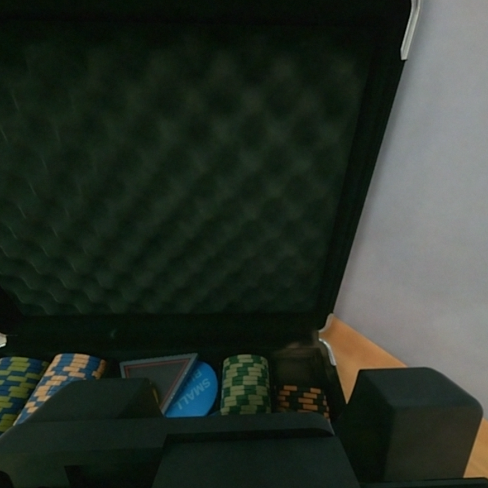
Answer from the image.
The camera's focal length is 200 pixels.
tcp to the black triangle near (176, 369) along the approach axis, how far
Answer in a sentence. Depth-wise, along the approach, the black triangle near (176, 369) lies in front of the fingers by 39 millimetres.
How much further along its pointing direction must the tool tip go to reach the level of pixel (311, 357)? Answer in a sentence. Projected onto the approach axis, the distance from the fingertips to pixel (311, 357) comes to 57 millimetres.
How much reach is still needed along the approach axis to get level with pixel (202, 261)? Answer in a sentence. Measured along the approach axis, the fingertips are short of pixel (202, 261) by 54 millimetres.
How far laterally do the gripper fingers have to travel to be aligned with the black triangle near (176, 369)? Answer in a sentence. To line the gripper up with the black triangle near (176, 369), it needs to move 65 millimetres left.
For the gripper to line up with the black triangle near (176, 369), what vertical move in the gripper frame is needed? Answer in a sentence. The gripper's vertical error to the black triangle near (176, 369), expressed in its own frame, is 6 millimetres up.
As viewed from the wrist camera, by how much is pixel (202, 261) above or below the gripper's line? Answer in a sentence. The up/down move of the end effector in its own frame that lines it up with pixel (202, 261) is 98 millimetres up.
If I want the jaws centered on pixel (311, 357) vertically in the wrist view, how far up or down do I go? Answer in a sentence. In gripper coordinates, the vertical delta from the gripper's pointing axis to pixel (311, 357) is 1 millimetre up.
